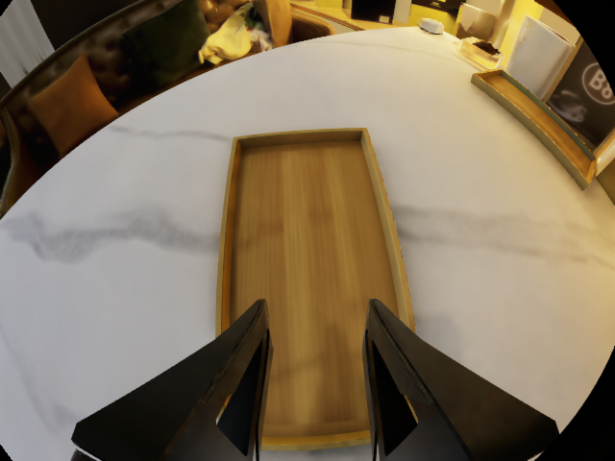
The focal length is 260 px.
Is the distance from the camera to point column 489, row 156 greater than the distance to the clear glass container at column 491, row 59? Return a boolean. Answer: false
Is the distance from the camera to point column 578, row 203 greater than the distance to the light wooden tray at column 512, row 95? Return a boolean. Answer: false
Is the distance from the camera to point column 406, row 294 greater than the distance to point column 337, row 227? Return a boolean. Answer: false
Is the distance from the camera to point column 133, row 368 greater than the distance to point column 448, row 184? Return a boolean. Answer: false
